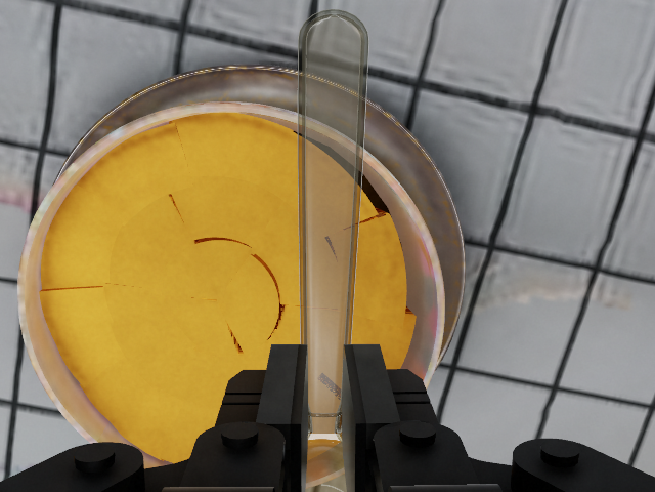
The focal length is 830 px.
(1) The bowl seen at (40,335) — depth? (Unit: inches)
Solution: ~9.3 in
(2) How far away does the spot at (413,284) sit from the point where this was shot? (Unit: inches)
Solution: ~9.7 in
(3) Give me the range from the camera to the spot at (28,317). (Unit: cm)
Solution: ~22.9 cm
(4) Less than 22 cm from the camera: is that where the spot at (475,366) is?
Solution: no
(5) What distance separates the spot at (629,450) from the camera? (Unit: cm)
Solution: ~31.0 cm
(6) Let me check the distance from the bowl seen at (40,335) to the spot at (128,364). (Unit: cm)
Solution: ~2.6 cm
